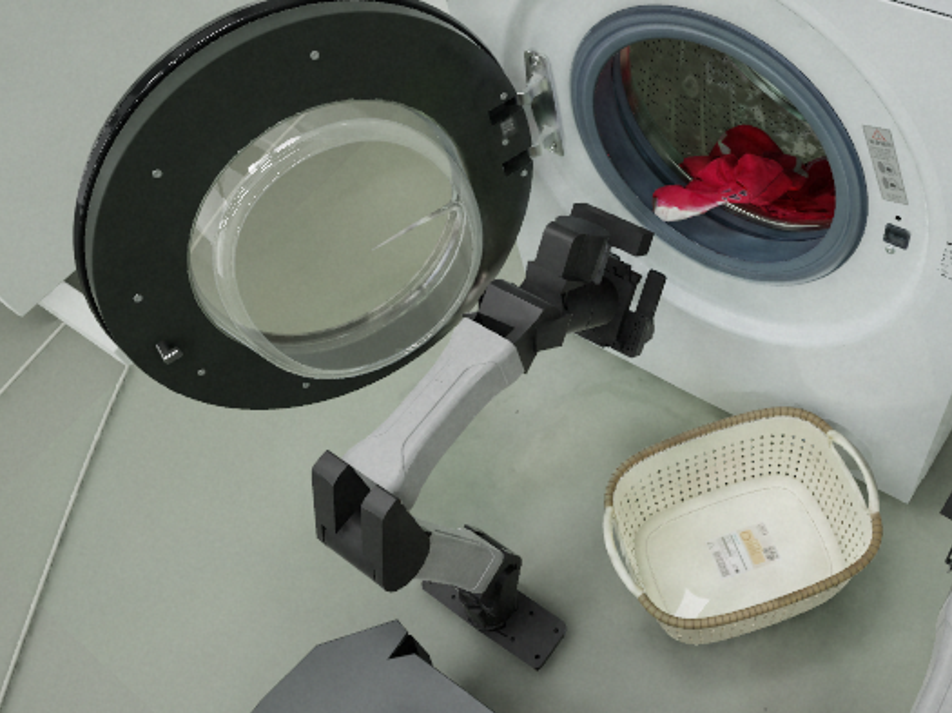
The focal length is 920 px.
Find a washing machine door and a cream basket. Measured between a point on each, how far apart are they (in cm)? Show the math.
Washing machine door: at (205, 211), depth ~ 83.0 cm
Cream basket: at (691, 550), depth ~ 120.6 cm
Difference across the image ~ 61.5 cm
Depth difference = 120.6 - 83.0 = 37.6 cm
Total distance = sqrt(difference across the image**2 + depth difference**2) = sqrt(61.5**2 + 37.6**2) = 72.1 cm
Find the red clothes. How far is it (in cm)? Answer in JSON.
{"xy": [742, 147], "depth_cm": 121.9}
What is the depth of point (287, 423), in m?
1.411
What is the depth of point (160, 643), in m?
1.249
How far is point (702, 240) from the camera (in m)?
1.070
